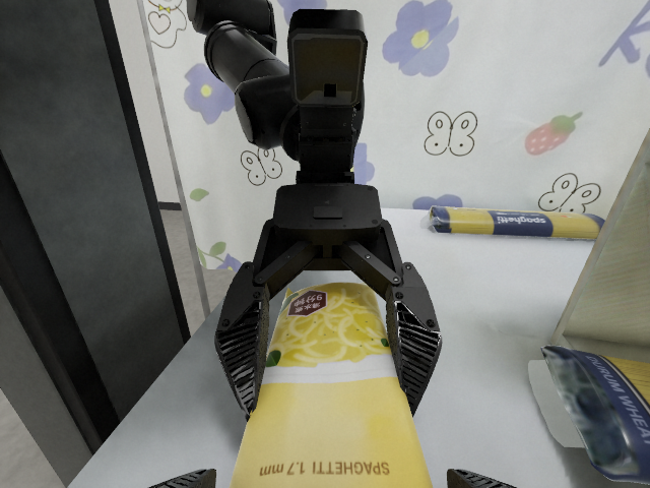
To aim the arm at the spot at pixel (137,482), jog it 11 cm to the left and 3 cm down.
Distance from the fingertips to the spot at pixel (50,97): 29 cm.
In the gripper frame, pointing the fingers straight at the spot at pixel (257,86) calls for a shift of 7 cm to the left and 28 cm up.
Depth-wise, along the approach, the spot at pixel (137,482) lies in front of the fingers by 4 cm.
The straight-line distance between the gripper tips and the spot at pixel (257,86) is 32 cm.
